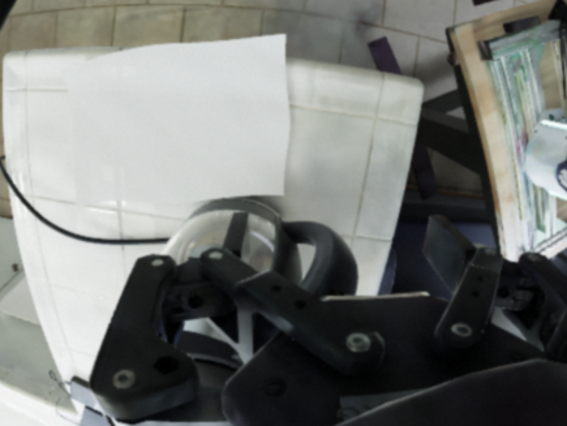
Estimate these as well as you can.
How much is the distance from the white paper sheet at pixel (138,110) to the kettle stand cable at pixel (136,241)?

172 mm.

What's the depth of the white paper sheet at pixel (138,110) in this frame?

367 mm.

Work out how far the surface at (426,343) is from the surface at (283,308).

37 mm.

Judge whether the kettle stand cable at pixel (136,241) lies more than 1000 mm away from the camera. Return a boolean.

False

